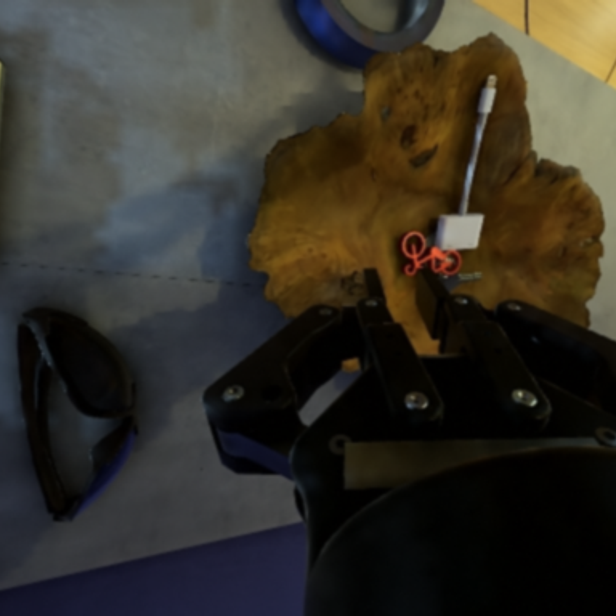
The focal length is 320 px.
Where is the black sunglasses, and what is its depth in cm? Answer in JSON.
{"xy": [101, 382], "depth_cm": 18.0}
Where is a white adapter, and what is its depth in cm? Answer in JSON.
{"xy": [467, 238], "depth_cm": 25.5}
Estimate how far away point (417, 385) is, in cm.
7.9
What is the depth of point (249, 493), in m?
0.270
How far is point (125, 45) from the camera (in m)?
0.167
